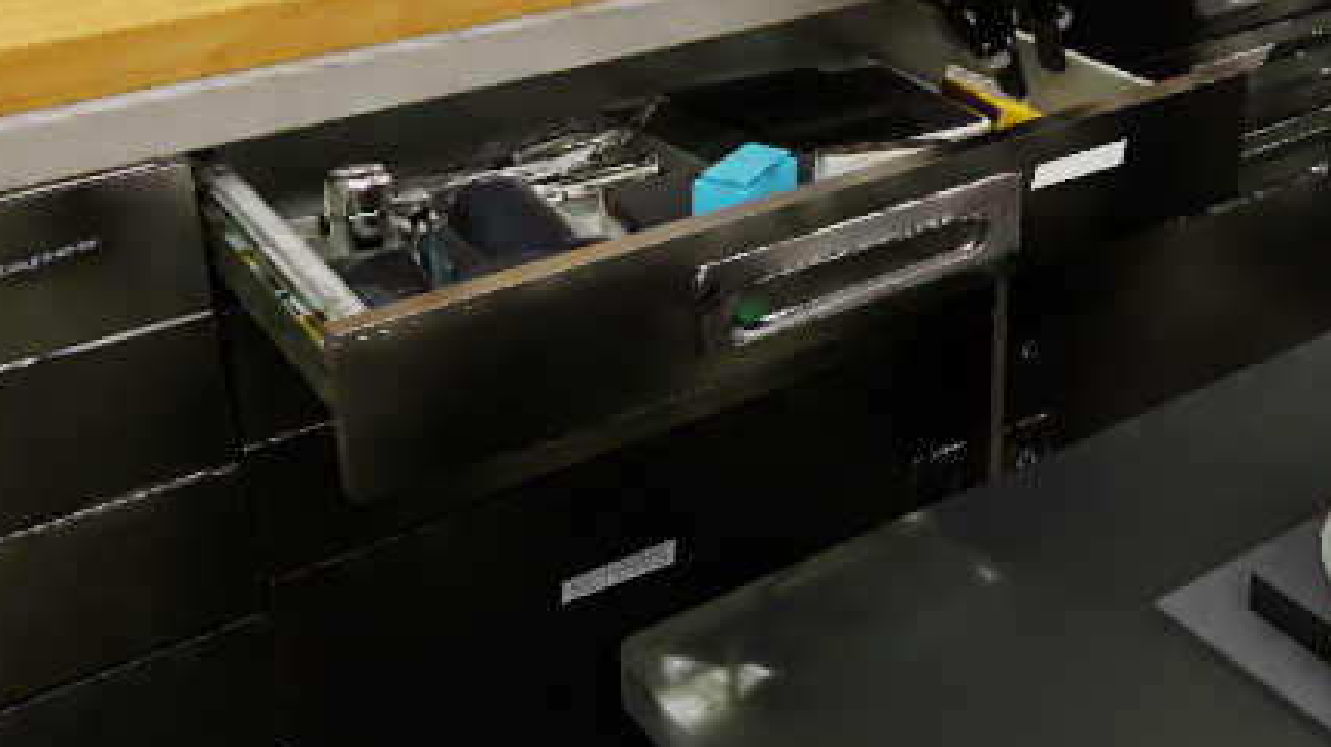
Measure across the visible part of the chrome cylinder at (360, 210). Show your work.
True size ~ 4.9 cm
Opposite edges: (353, 164), (368, 252)
Size in pixels = sqrt((368 - 353)**2 + (252 - 164)**2) = 89 px
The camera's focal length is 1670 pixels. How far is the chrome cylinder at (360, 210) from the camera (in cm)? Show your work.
Depth = focal length * true size / size in pixels = 1670 * 4.9 / 89 = 91.9 cm
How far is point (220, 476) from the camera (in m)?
0.928
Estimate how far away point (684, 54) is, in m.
1.273
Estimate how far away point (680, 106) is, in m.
1.110
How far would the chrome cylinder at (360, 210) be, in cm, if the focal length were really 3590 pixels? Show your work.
Depth = focal length * true size / size in pixels = 3590 * 4.9 / 89 = 197.7 cm
